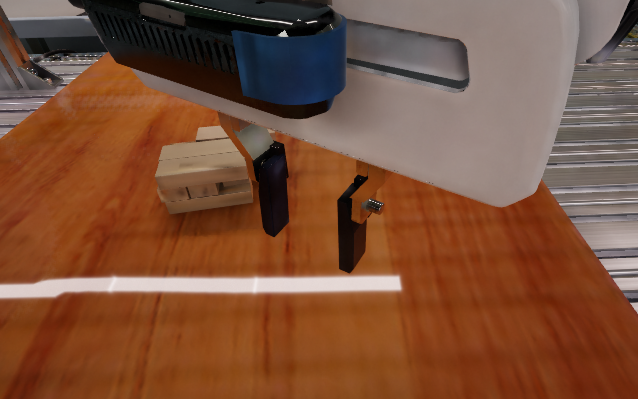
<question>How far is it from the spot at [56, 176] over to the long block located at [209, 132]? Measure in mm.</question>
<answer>171 mm</answer>
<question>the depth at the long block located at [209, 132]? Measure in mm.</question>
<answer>373 mm</answer>
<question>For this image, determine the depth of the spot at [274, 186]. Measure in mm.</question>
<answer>216 mm</answer>
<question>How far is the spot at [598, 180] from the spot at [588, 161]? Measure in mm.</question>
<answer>34 mm</answer>
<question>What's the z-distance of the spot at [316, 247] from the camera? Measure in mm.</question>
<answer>313 mm</answer>
